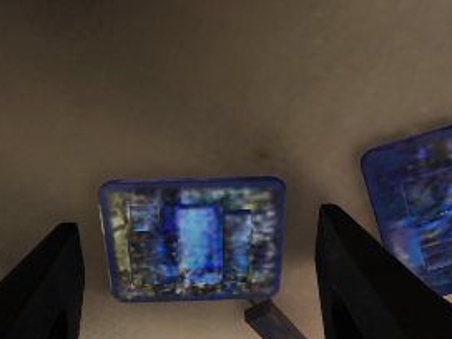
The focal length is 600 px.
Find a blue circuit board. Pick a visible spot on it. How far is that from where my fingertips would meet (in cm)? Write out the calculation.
Where the fingertips would meet: pixel (199, 238), depth ≈ 11.2 cm
Blue circuit board: pixel (142, 235), depth ≈ 10.8 cm
Forward = object depth − fingertip depth = 10.8 − 11.2 = -0.4 cm
Right of the fingertips ≈ -1.0 cm
Down from the fingertips ≈ -0.2 cm
Straight-line distance = √(forward² + right² + down²) = √((-0.4)² + (-1.0)² + (-0.2)²) = 1.1 cm
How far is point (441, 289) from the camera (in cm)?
11.9
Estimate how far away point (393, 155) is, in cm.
10.1
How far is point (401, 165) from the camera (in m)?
0.102
